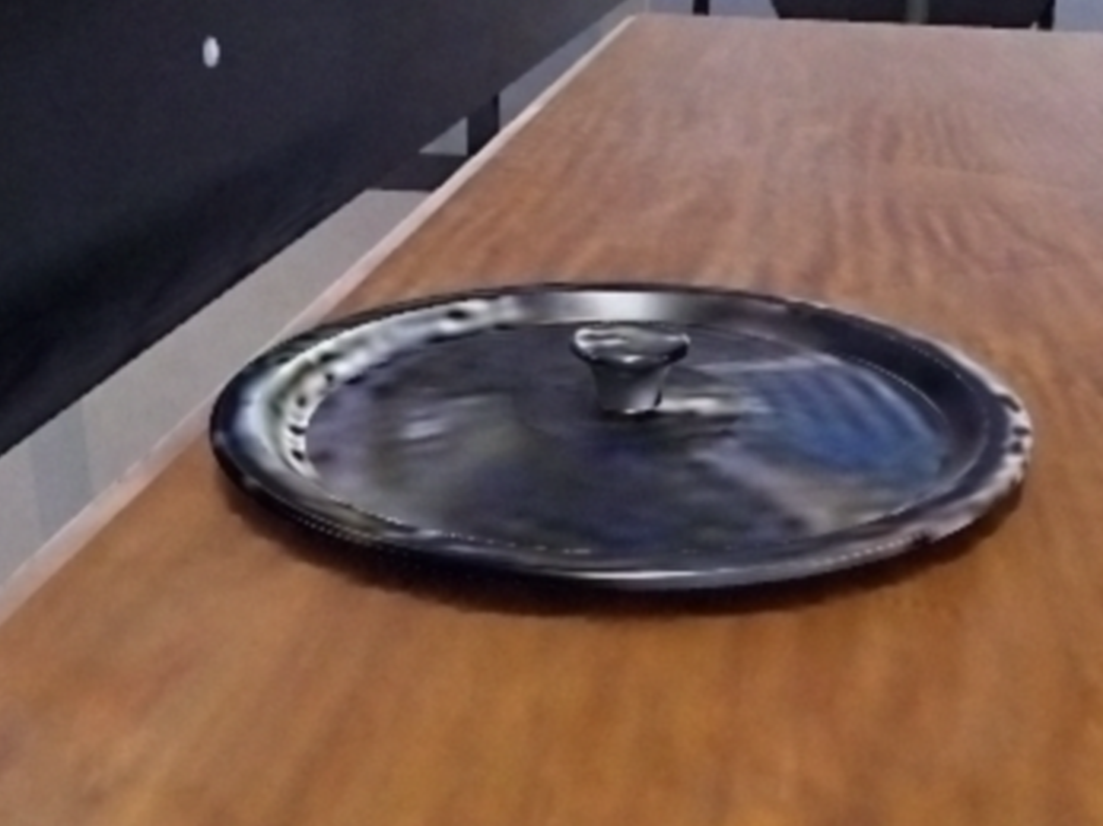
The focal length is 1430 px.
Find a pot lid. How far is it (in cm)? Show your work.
Pixel: (761, 443)
Endpoints: (210, 436), (1032, 436)
Size in pixels = 1032 − 210 = 822 px
Actual size ≈ 9.4 cm
Distance from the camera = focal length × actual size ÷ size in pixels = 1430 × 9.4 ÷ 822 = 16.4 cm
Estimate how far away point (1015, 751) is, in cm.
11.6
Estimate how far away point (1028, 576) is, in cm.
14.5
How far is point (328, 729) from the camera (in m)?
0.115
